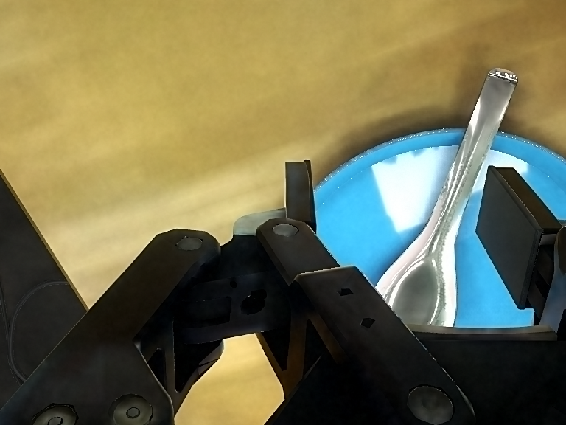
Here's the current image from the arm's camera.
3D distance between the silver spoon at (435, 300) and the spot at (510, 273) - 17 cm.
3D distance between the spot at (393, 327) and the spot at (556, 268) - 5 cm.
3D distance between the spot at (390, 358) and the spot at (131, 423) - 4 cm.
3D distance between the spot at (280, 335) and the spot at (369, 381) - 5 cm.
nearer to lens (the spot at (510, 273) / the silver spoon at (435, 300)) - The spot at (510, 273).
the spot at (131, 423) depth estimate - 8 cm.
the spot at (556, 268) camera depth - 12 cm.
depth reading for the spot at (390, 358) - 8 cm.
